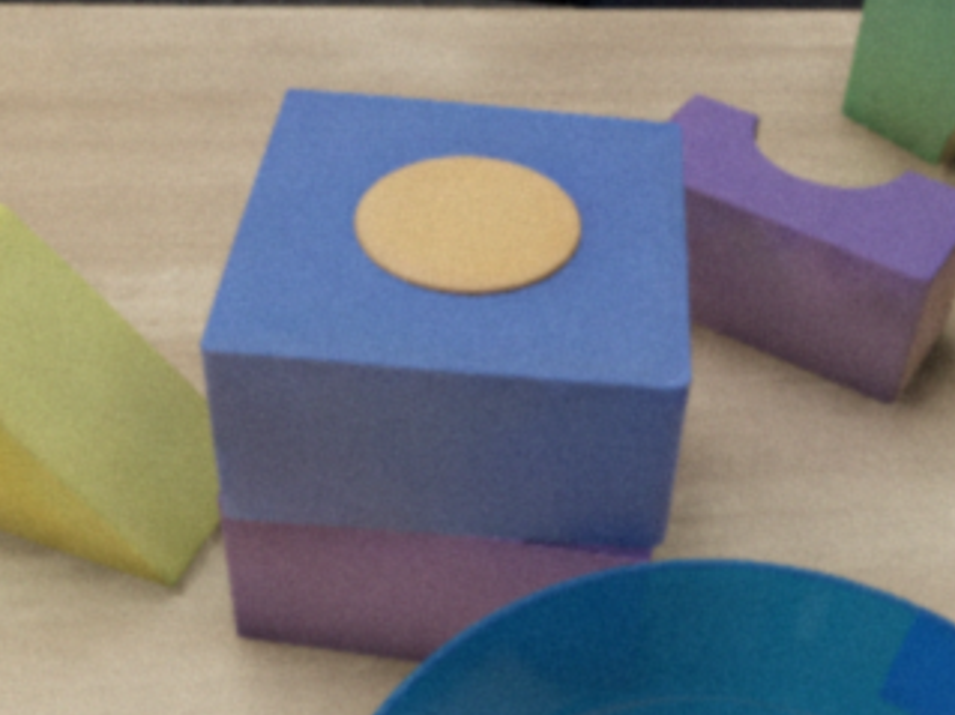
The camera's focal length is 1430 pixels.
Query: Any idea how wide the blue block at [354, 429] is? I need it in mm. Write numbers in words.
Result: Seventy-five millimetres
Query: Could you check which is nearer to the camera, the blue block at [354, 429] or the purple arch at [872, 315]?
Result: The blue block
Query: Estimate the distance that separates the blue block at [354, 429] and the orange cylinder at [528, 219]. I need it in mm. Write numbers in words.
Result: Forty-eight millimetres
Query: Please tell me the depth of the orange cylinder at [528, 219] as seen from the camera. I need it in mm. Write numbers in words.
Result: Two hundred forty-four millimetres
